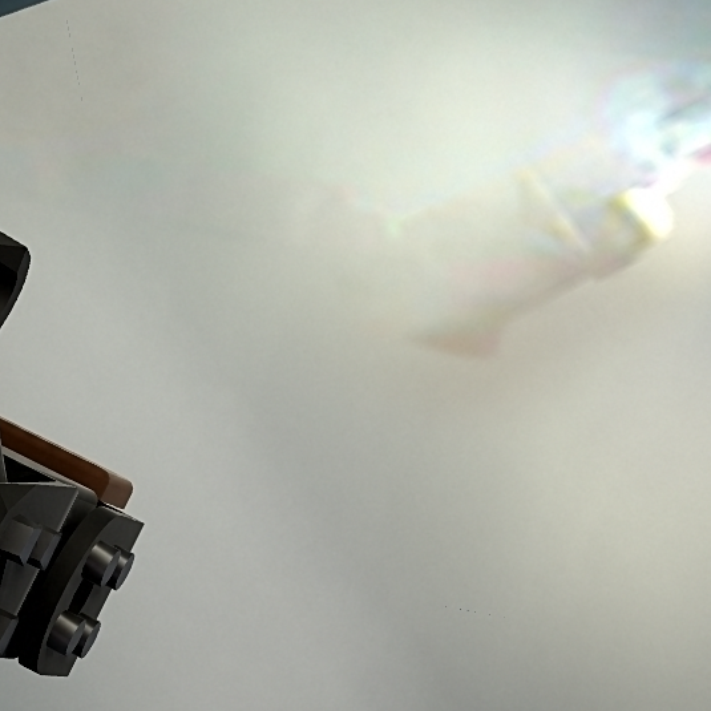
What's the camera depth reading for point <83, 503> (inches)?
10.5 inches

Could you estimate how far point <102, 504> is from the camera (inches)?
10.9 inches

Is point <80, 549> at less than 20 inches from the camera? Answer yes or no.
yes

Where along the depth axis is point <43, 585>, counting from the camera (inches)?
10.0 inches

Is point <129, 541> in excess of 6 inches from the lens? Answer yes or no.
yes

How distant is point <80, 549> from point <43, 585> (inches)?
0.2 inches

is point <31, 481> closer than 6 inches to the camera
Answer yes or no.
no

